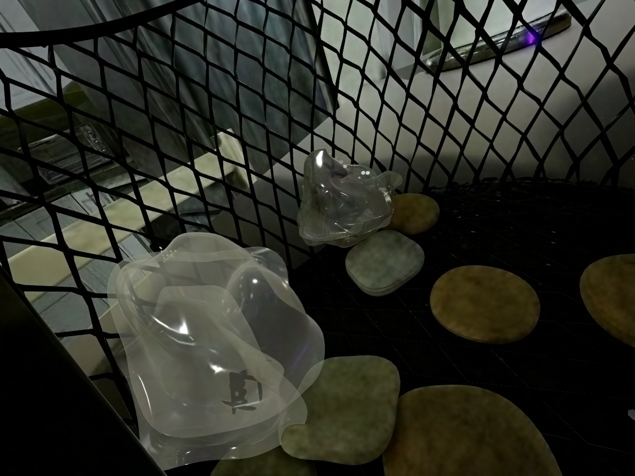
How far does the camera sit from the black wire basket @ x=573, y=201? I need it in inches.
Approx. 3.4 inches
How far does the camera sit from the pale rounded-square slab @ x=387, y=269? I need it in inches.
Approx. 3.1 inches
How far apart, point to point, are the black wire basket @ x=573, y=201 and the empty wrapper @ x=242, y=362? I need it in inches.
Approx. 4.4 inches
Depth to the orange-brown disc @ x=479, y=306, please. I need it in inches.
Approx. 2.5 inches
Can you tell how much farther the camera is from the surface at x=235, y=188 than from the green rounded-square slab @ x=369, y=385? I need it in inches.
Approx. 1.6 inches
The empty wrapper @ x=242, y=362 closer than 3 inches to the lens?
Yep
